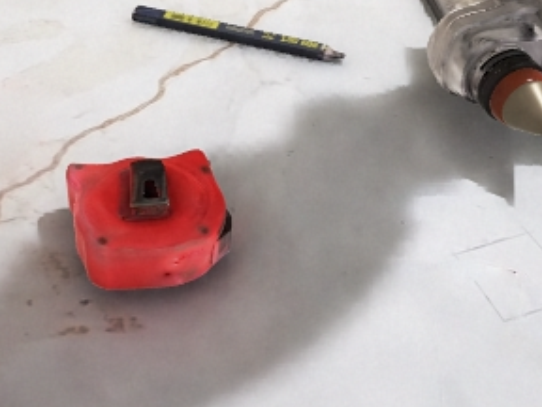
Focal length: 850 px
Input: Would the red tape measure make it through a 180 mm-wide passage?
Output: yep
